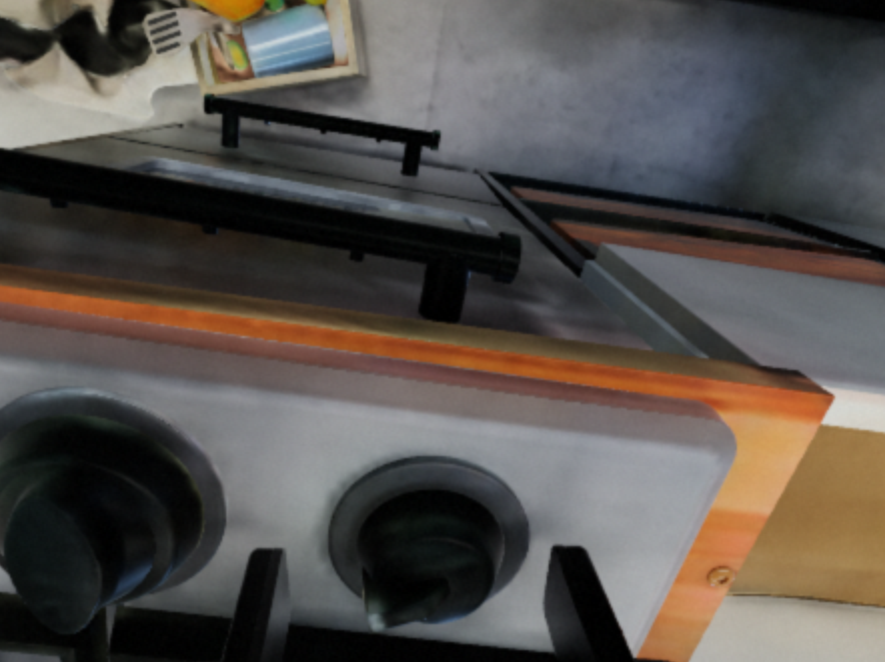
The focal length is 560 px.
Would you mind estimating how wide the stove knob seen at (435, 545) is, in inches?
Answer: About 1.3 in across.
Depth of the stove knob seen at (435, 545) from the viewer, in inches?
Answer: Around 4.8 in.
